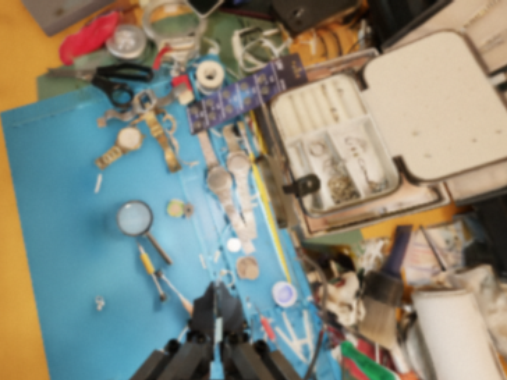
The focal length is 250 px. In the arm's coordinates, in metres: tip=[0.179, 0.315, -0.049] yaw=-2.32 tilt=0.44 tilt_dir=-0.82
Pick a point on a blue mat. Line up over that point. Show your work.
Blue mat: pixel (124, 331)
Going straight down, the gripper lands at: (217, 280)
Error right in the image ~ -0.119 m
Error up in the image ~ -0.082 m
Image right, in the arm's axes = (cos(yaw), sin(yaw)) = (cos(-2.32), sin(-2.32)) = (-0.681, -0.732)
Image up, in the arm's axes = (-sin(yaw), cos(yaw)) = (0.732, -0.681)
Move = error right * image right + error up * image up = -0.119 * (-0.681, -0.732) + (-0.082) * (0.732, -0.681) = (0.021, 0.143) m
Target = tip + move = (0.179, 0.315) + (0.021, 0.143) = (0.200, 0.458) m
Distance to move = sqrt(0.021**2 + 0.143**2) = 0.145 m
Lined up already (within 0.02 m)? 0.145 >= 0.02, so no
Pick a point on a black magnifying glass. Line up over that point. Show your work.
Black magnifying glass: pixel (127, 215)
Going straight down, the gripper lands at: (217, 280)
Error right in the image ~ -0.123 m
Error up in the image ~ 0.072 m
Image right, in the arm's axes = (cos(yaw), sin(yaw)) = (cos(-2.32), sin(-2.32)) = (-0.681, -0.732)
Image up, in the arm's axes = (-sin(yaw), cos(yaw)) = (0.732, -0.681)
Move = error right * image right + error up * image up = -0.123 * (-0.681, -0.732) + 0.072 * (0.732, -0.681) = (0.136, 0.041) m
Target = tip + move = (0.179, 0.315) + (0.136, 0.041) = (0.315, 0.356) m
Distance to move = sqrt(0.136**2 + 0.041**2) = 0.142 m
Lined up already (within 0.02 m)? 0.142 >= 0.02, so no
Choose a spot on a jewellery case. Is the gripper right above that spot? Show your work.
Jewellery case: pixel (447, 85)
Going straight down, the gripper lands at: (217, 280)
Error right in the image ~ 0.242 m
Error up in the image ~ 0.195 m
Image right, in the arm's axes = (cos(yaw), sin(yaw)) = (cos(-2.32), sin(-2.32)) = (-0.681, -0.732)
Image up, in the arm's axes = (-sin(yaw), cos(yaw)) = (0.732, -0.681)
Move = error right * image right + error up * image up = 0.242 * (-0.681, -0.732) + 0.195 * (0.732, -0.681) = (-0.022, -0.310) m
Target = tip + move = (0.179, 0.315) + (-0.022, -0.310) = (0.157, 0.005) m
Distance to move = sqrt((-0.022)**2 + (-0.310)**2) = 0.311 m
Lined up (within 0.02 m)? 0.311 >= 0.02, so no
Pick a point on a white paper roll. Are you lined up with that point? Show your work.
White paper roll: pixel (456, 345)
Going straight down, the gripper lands at: (217, 280)
Error right in the image ~ 0.270 m
Error up in the image ~ -0.081 m
Image right, in the arm's axes = (cos(yaw), sin(yaw)) = (cos(-2.32), sin(-2.32)) = (-0.681, -0.732)
Image up, in the arm's axes = (-sin(yaw), cos(yaw)) = (0.732, -0.681)
Move = error right * image right + error up * image up = 0.270 * (-0.681, -0.732) + (-0.081) * (0.732, -0.681) = (-0.243, -0.142) m
Target = tip + move = (0.179, 0.315) + (-0.243, -0.142) = (-0.064, 0.173) m
Distance to move = sqrt((-0.243)**2 + (-0.142)**2) = 0.281 m
Lined up (within 0.02 m)? 0.281 >= 0.02, so no
